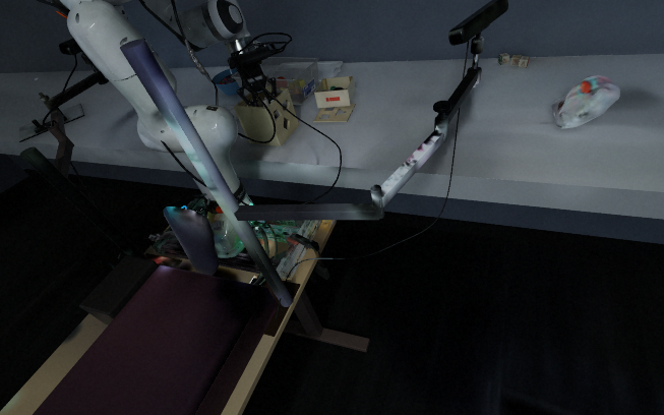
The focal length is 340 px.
The dark grey box located at (105, 302) and the crumpled packet located at (597, 87) are 142.9 cm apart.
The surface at (298, 227) and the surface at (489, 258) are 138.4 cm apart.
The surface at (410, 163) and the surface at (346, 48) are 119.2 cm apart.
The surface at (381, 302) and the surface at (302, 285) are 106.1 cm apart.
Of the surface at (489, 258) and the crumpled packet located at (597, 87), the camera is closer to the crumpled packet located at (597, 87).
The z-distance from the camera to the dark grey box located at (105, 302) is 88.9 cm.
The surface at (422, 262) sits 200.6 cm from the camera.
Measured from the camera, the surface at (410, 163) is 61.6 cm away.
